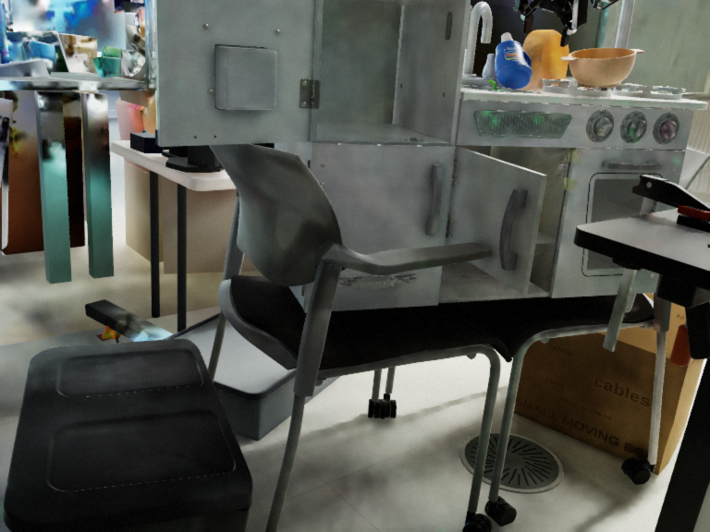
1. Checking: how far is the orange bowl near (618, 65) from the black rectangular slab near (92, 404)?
1.13 m
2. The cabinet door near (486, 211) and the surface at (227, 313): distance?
0.52 m
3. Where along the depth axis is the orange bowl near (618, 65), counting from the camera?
1.21 m
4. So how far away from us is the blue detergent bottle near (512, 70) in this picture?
1.30 m
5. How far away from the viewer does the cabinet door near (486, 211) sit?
1.08 m
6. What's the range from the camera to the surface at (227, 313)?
1.26 m
